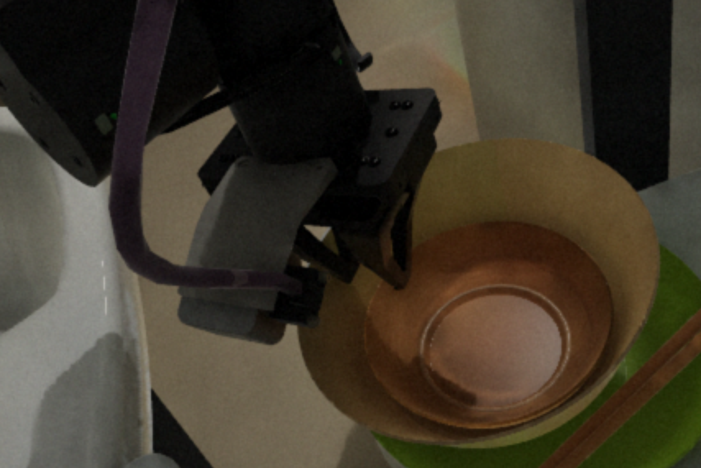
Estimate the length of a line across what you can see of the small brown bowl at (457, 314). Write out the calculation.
Real span ≈ 12.3 cm
Edge pixels: (407, 407), (573, 241)
Span in the image = √((573 - 407)² + (407 - 241)²) = 235 px
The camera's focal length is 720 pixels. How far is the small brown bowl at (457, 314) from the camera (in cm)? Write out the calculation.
Depth = focal length · real span / span in the image = 720 · 12.3 / 235 = 37.7 cm
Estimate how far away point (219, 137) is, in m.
2.025
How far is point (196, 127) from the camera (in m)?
2.101
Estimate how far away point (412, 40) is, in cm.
208.8
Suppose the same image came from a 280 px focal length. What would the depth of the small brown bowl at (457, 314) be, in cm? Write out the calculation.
Depth = focal length · real span / span in the image = 280 · 12.3 / 235 = 14.7 cm
